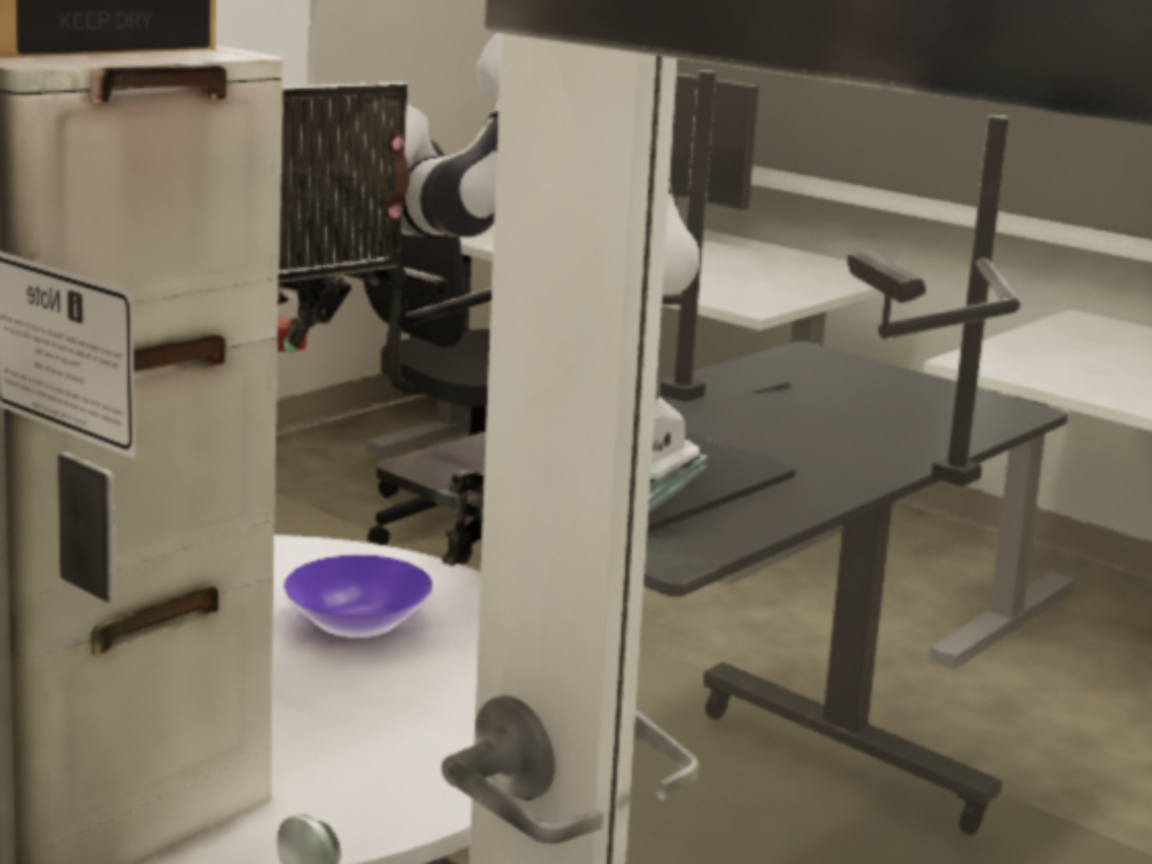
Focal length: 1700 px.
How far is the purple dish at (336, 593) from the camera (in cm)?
228.7
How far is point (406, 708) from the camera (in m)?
2.095
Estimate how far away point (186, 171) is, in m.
1.618
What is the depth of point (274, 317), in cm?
173.8
